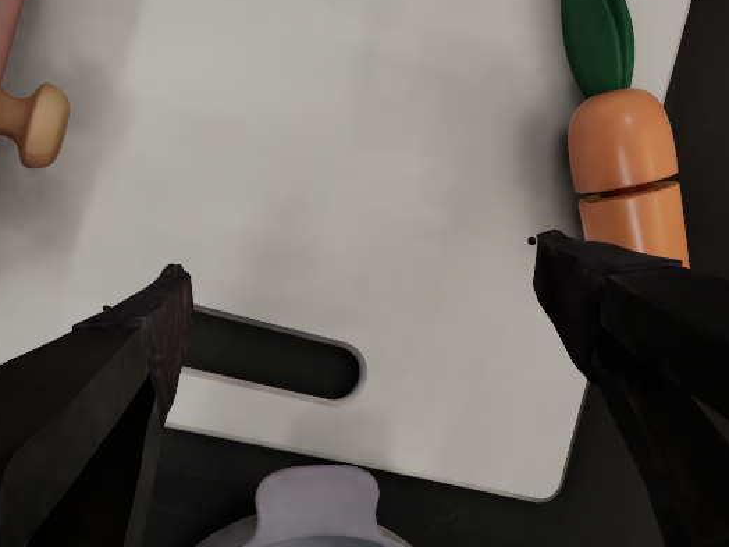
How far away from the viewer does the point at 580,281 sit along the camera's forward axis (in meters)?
0.132

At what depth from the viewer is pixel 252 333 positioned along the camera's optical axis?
27.9 centimetres

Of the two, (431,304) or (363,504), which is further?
(431,304)

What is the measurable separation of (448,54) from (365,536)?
0.175m

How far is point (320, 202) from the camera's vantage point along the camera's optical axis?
0.279 m

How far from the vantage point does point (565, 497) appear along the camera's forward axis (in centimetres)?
32.9

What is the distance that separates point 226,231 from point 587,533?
0.203 m

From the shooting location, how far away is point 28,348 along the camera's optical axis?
0.815 ft

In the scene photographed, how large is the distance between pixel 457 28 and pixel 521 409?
0.495 feet

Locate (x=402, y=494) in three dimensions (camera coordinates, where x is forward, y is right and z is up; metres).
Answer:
(0.303, 0.015, -0.087)

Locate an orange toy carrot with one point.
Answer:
(601, 45)

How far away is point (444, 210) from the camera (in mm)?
296

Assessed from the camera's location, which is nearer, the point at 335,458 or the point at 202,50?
the point at 202,50

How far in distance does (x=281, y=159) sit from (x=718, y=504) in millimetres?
194

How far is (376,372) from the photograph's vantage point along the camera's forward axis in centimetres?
29.0

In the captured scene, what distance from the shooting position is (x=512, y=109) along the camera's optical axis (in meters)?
0.303

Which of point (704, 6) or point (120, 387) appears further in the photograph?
point (704, 6)

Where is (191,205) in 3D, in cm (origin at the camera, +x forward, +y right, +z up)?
(26.4, -6.0, 2.3)
